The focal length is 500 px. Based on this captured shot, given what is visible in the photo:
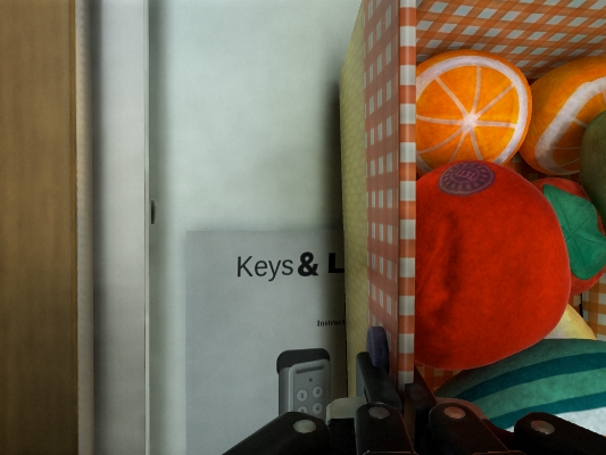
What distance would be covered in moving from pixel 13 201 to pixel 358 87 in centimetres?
13.2

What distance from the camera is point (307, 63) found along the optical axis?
23.3 centimetres

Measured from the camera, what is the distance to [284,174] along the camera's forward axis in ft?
0.762

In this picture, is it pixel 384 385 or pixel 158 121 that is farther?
pixel 158 121

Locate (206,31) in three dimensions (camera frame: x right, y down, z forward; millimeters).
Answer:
(-43, -86, 219)

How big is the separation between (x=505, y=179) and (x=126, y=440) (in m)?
0.145

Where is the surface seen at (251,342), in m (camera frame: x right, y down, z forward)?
(-0.024, 0.053, 0.229)

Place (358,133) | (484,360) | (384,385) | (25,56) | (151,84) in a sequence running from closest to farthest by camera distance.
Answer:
(25,56)
(384,385)
(484,360)
(358,133)
(151,84)

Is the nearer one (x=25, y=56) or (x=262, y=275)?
(x=25, y=56)

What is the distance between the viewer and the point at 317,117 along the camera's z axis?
23.6 cm

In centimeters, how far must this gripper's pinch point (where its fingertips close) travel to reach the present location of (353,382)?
6.1

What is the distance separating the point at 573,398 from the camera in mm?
172

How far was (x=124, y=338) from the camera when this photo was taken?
0.417 ft

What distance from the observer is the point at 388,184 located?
15.1 centimetres

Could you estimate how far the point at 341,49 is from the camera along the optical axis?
23.8 centimetres

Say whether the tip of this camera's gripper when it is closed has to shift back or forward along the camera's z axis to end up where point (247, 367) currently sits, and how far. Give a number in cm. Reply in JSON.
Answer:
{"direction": "forward", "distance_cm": 6.3}

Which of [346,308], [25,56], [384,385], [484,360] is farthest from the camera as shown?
[346,308]

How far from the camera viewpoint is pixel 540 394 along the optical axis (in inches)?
6.87

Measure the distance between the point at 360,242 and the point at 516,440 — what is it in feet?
0.307

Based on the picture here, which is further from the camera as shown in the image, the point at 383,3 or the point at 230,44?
the point at 230,44

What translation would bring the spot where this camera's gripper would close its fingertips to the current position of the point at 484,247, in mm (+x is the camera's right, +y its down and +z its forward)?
(33, -44, -3)

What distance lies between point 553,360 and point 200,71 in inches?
7.20

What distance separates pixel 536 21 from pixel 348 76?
0.077m

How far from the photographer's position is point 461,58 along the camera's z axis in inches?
8.08

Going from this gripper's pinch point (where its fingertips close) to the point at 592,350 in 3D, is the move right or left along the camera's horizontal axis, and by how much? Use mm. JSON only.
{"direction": "right", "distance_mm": 80}

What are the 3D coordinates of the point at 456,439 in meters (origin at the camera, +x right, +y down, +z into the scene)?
(0.033, 0.046, 0.109)

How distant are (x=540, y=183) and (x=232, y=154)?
0.134m
